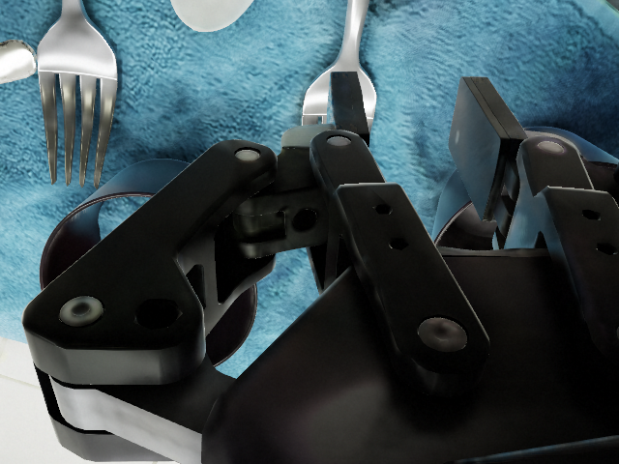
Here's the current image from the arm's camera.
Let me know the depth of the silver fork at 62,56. 23.9 cm
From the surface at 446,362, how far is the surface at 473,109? 9.4 cm
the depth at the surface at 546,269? 9.9 cm
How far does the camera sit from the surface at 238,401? 7.5 cm
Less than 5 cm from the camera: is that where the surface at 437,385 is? no
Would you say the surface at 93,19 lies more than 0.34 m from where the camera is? no
